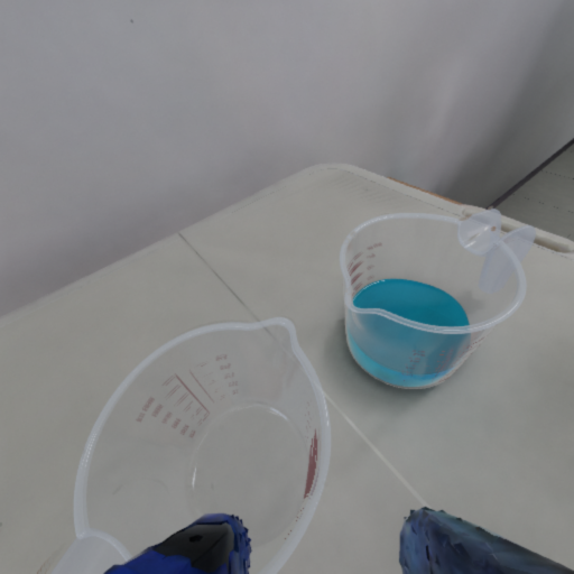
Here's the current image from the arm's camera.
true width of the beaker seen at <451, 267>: 81 millimeters
